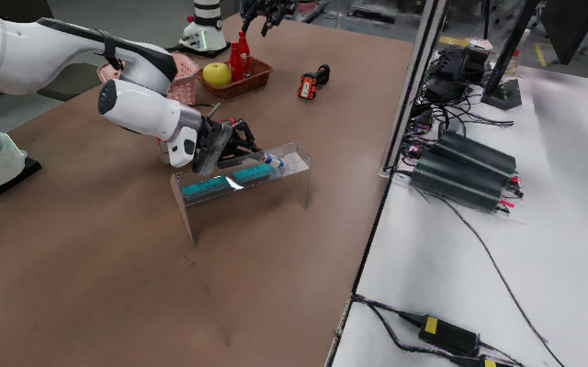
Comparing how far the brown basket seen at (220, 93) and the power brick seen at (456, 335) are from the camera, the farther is the brown basket.
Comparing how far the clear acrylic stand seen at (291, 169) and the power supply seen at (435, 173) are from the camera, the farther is the power supply.
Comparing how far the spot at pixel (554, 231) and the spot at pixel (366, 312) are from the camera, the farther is the spot at pixel (554, 231).
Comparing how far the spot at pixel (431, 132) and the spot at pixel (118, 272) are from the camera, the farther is the spot at pixel (431, 132).
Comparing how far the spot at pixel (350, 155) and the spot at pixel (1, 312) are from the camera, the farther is the spot at pixel (350, 155).
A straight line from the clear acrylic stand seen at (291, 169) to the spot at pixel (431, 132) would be 0.691 meters long.
